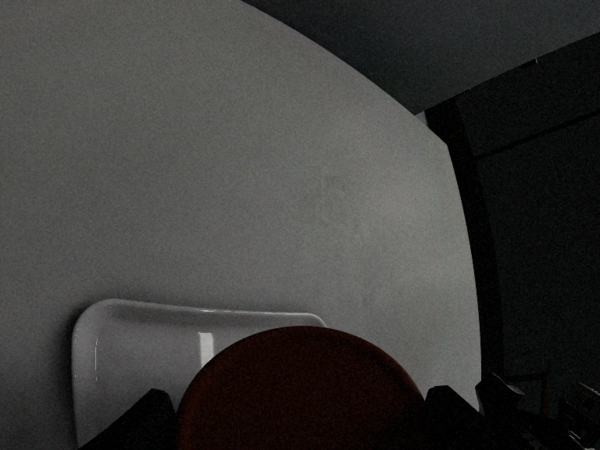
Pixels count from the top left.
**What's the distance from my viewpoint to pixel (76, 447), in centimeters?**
Pixel (76, 447) sits about 10.2 cm away.

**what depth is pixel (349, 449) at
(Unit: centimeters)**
The depth is 6.7 cm.

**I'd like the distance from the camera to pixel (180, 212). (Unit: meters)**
That's 0.192 m.

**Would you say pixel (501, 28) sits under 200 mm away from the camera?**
no

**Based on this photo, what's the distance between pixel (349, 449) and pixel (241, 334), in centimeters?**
The distance is about 13.7 cm.

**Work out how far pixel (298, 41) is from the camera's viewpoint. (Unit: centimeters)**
Roughly 34.1 cm.

